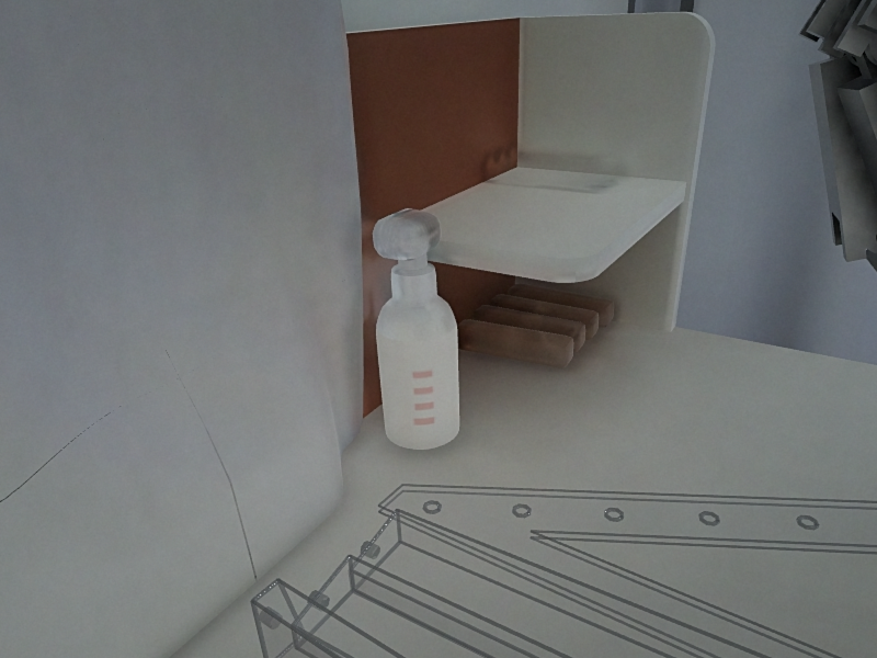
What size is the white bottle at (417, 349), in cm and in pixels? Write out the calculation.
True size ~ 9.8 cm
Opposite edges: (412, 260), (423, 449)
Size in the image = sqrt((423 - 412)**2 + (449 - 260)**2) = 189 px
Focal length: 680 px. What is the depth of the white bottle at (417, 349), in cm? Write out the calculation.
Depth = focal length * true size / size in the image = 680 * 9.8 / 189 = 35.3 cm
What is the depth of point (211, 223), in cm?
25.2
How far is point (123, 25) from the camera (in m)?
0.208
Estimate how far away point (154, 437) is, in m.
0.235
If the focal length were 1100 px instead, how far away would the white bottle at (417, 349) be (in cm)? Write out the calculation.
Depth = focal length * true size / size in the image = 1100 * 9.8 / 189 = 57.0 cm
